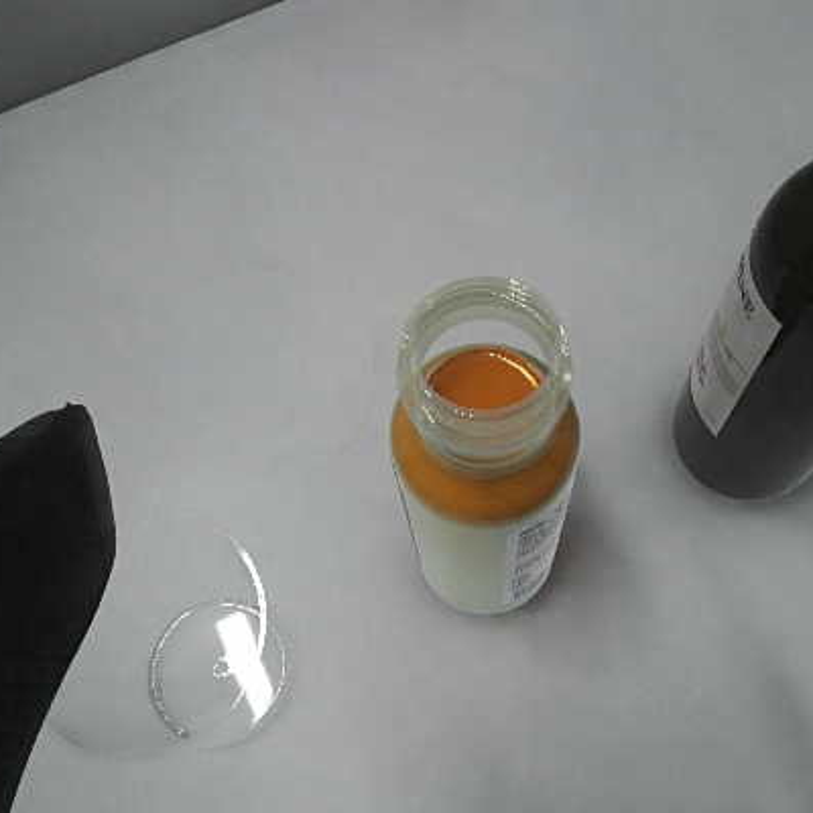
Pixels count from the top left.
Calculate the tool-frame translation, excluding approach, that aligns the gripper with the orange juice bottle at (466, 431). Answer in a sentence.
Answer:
It's 0.004 m left and 0.043 m down in the gripper's frame.
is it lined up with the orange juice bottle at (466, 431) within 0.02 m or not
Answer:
No.
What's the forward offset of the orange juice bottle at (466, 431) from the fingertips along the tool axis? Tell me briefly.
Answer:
Close to 0.078 m.
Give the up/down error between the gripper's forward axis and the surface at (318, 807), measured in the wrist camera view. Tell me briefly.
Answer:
0.233 m down relative to the gripper axis.
